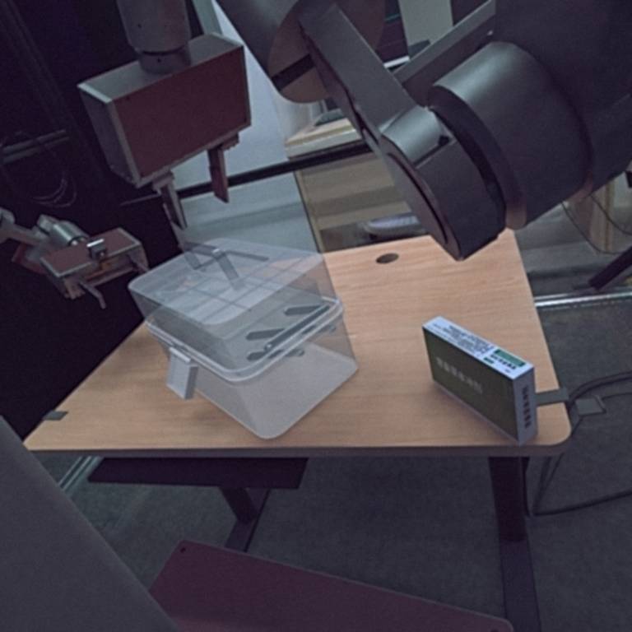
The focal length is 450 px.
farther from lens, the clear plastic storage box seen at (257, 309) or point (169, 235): Point (169, 235)
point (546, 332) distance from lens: 152cm
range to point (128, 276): 213cm
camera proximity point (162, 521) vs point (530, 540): Point (530, 540)
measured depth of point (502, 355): 45cm
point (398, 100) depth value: 20cm
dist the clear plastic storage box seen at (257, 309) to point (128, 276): 183cm
